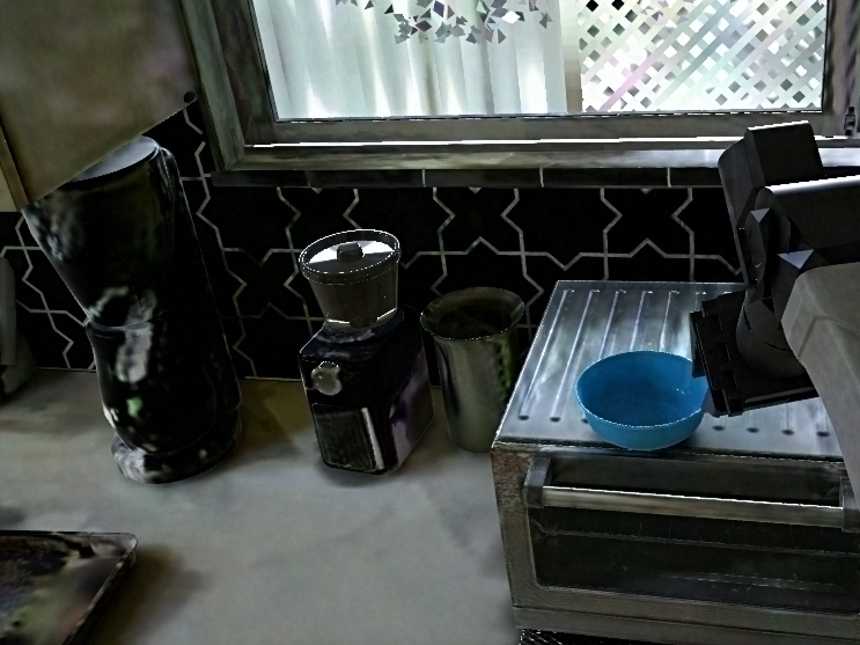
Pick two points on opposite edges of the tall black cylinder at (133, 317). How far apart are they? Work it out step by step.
True size ~ 15.8 cm
Edges: (87, 335), (211, 289)
Apparent size = sqrt((211 - 87)**2 + (335 - 289)**2) = 132 px
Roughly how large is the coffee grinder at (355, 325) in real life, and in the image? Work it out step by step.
True size ~ 30.8 cm
Edges: (340, 232), (381, 474)
Apparent size = sqrt((381 - 340)**2 + (474 - 232)**2) = 245 px
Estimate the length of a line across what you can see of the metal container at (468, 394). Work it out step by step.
True size ~ 21.0 cm
Edges: (464, 450), (474, 287)
Apparent size = sqrt((474 - 464)**2 + (450 - 287)**2) = 163 px
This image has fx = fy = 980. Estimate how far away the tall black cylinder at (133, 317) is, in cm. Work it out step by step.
Distance = focal length * true size / apparent size = 980 * 15.8 / 132 = 117.3 cm
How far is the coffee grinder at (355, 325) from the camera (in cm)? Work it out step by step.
Distance = focal length * true size / apparent size = 980 * 30.8 / 245 = 123.2 cm
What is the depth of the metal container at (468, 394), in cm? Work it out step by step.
Distance = focal length * true size / apparent size = 980 * 21.0 / 163 = 126.3 cm
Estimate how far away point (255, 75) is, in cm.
128.3
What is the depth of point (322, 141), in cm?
131.1
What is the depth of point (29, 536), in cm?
115.6
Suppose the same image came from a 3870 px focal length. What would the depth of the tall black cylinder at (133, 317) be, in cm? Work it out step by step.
Distance = focal length * true size / apparent size = 3870 * 15.8 / 132 = 463.2 cm
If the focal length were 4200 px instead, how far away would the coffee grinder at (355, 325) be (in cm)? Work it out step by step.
Distance = focal length * true size / apparent size = 4200 * 30.8 / 245 = 528.0 cm
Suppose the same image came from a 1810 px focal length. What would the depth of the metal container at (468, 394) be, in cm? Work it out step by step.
Distance = focal length * true size / apparent size = 1810 * 21.0 / 163 = 233.2 cm
